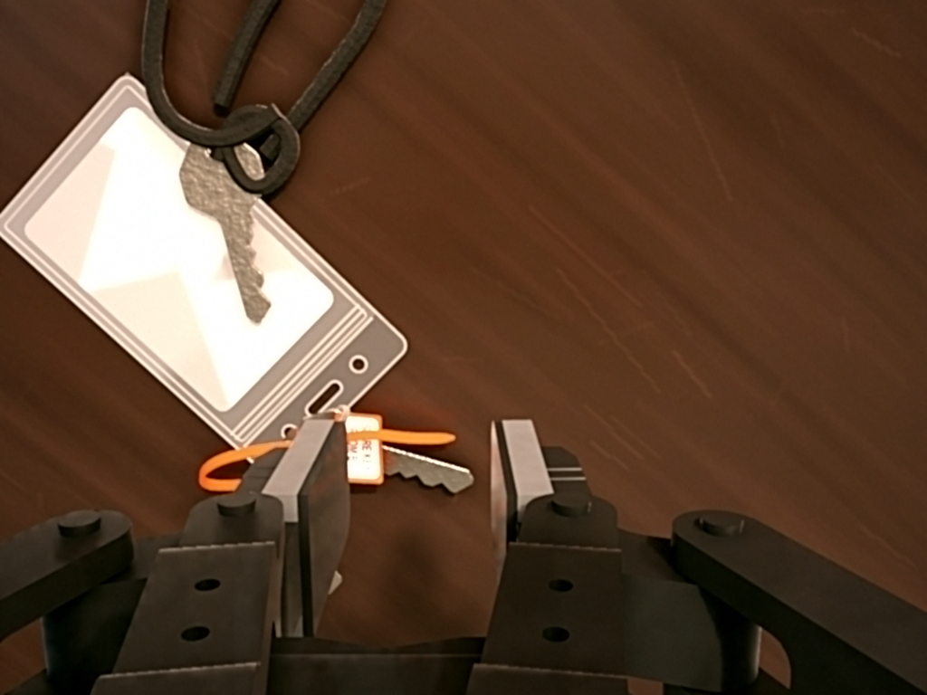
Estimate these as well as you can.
Prompt: How far is the spot at column 425, row 270 from the end of the gripper fingers? [cm] Just the number.
Response: 12.4

Prompt: Need the left-right offset of the spot at column 828, row 88 wrt the fingertips. [cm] Just the number. Count right as positive.
Response: +11.2

Prompt: How far in front of the end effector tip, along its axis, is the spot at column 828, row 88? [cm] Just the number.
Response: 12.3

Prompt: Where does the spot at column 753, row 377 sit laterally compared with the fingertips? [cm] Just the number. Positive means right.
Response: +9.7

Prompt: How much reach is still needed along the approach axis to get level with the spot at column 753, row 377? [cm] Just the number.
Response: 12.3

